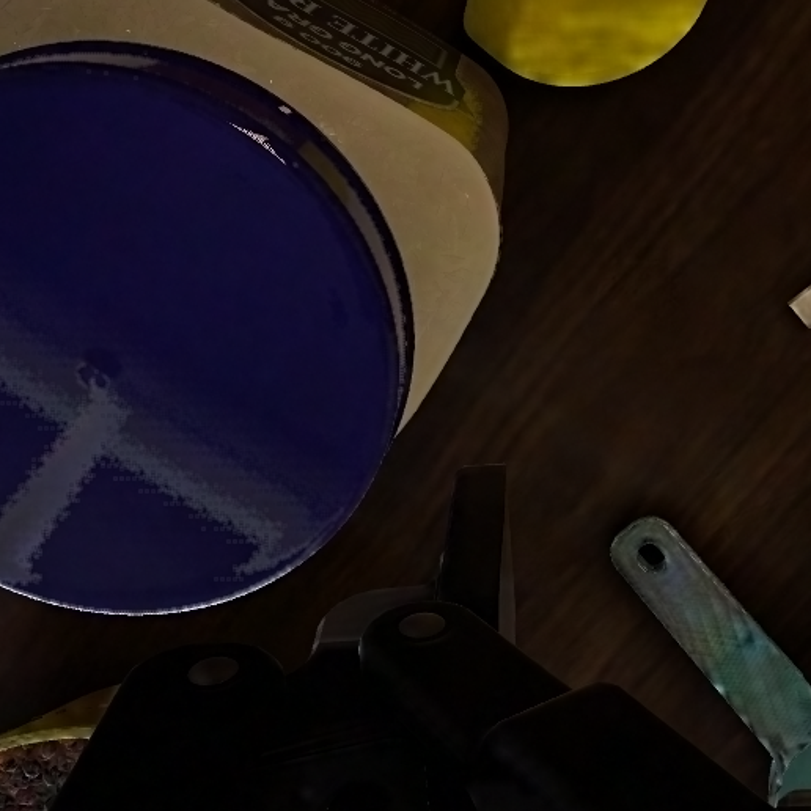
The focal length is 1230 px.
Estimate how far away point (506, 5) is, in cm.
28.0
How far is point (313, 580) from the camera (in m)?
0.38
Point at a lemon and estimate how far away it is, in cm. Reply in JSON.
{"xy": [558, 19], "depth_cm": 27.6}
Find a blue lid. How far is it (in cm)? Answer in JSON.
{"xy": [145, 264], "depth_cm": 18.2}
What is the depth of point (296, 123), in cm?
18.9
